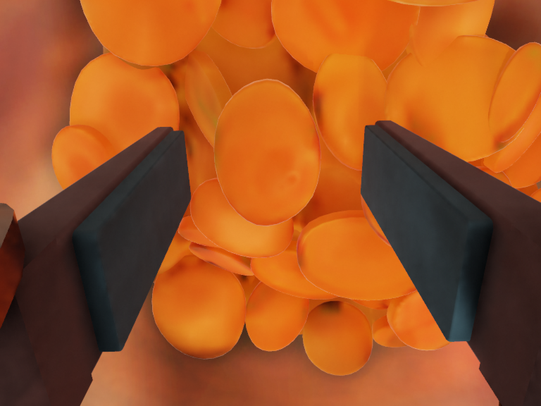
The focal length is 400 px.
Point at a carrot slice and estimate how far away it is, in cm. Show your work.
Pixel: (263, 193)
Edge pixels: (251, 82), (282, 221)
Size in the image = sqrt((282 - 251)^2 + (221 - 82)^2) = 142 px
Physical size: about 4.4 cm
Distance = focal length * physical size / size in the image = 400 * 4.4 / 142 = 12.4 cm
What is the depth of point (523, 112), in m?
0.12
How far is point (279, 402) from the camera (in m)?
0.17
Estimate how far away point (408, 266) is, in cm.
7.4
